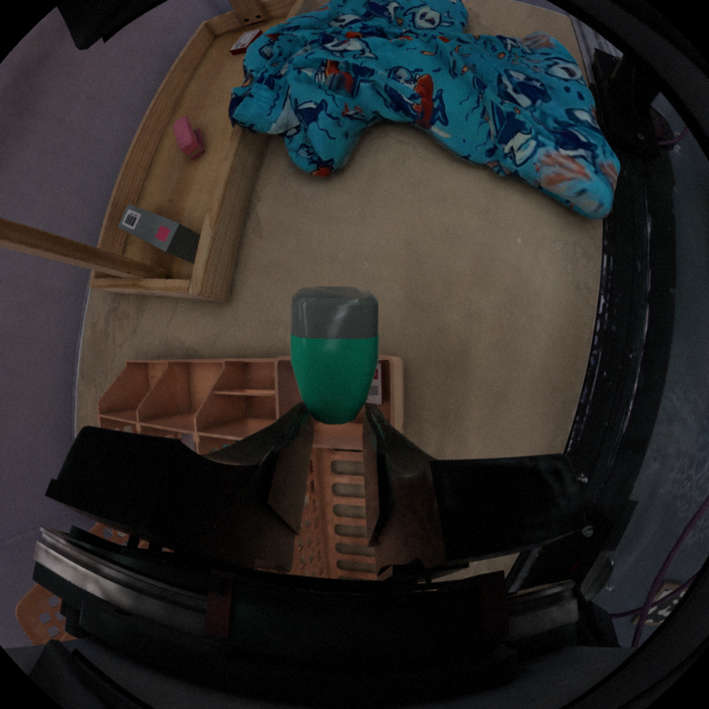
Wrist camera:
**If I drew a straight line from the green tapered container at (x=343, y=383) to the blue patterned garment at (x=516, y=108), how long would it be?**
33.3 cm.

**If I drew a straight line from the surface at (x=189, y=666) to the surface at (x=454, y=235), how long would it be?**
32.1 cm.

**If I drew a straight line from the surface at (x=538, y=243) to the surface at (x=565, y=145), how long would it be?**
10.7 cm.

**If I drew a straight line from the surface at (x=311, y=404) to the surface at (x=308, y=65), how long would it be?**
35.3 cm.

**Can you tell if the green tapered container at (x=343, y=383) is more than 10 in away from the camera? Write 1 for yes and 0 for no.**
0

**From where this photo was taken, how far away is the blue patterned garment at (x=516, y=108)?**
22.6 cm.

